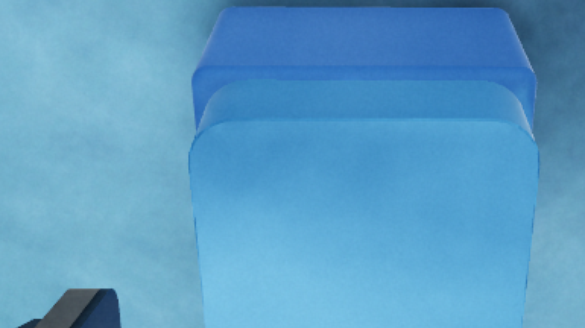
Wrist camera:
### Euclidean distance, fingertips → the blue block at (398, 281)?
1.5 cm.

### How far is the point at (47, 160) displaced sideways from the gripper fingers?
7.9 cm to the left.

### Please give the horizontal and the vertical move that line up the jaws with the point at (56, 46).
7.2 cm to the left / 4.1 cm up.

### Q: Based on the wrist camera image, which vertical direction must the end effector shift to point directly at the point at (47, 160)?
Up.

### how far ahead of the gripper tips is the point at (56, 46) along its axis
6.1 cm.

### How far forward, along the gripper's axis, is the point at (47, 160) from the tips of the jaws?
6.8 cm.

